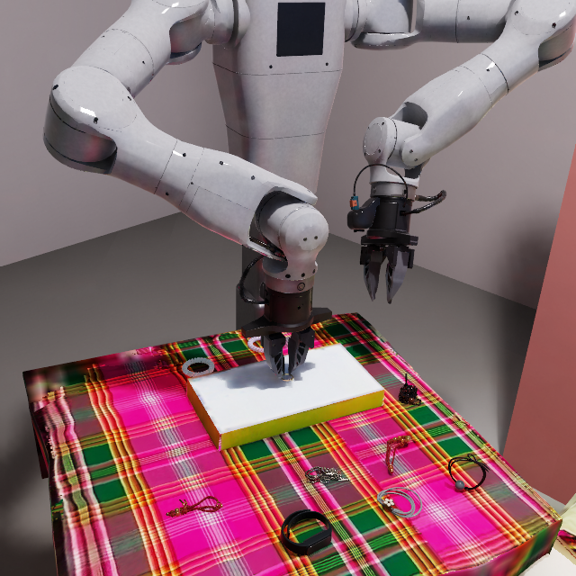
The distance between the lens and the grey elastic hair tie at pixel (387, 504) is 889 mm.
The distance from the camera to the black hair tie at pixel (459, 485) is 924 mm.
Looking through the camera, point (350, 378) is about 1106 mm away.
The dark beaded accessory at pixel (407, 392) is more remote from the camera than the beaded hairpin at pixel (317, 475) by 165 mm.
